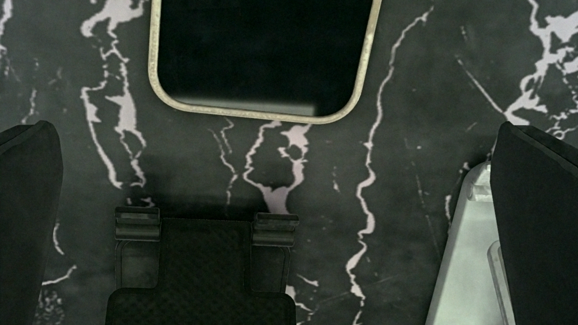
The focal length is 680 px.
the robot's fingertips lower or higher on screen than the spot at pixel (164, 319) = Higher
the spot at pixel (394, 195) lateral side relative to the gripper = Right
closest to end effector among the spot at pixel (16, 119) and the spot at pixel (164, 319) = The spot at pixel (164, 319)
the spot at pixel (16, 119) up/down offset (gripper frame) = 0.011 m down
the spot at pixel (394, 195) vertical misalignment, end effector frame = 0.049 m down
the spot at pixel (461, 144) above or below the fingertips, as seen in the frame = Above
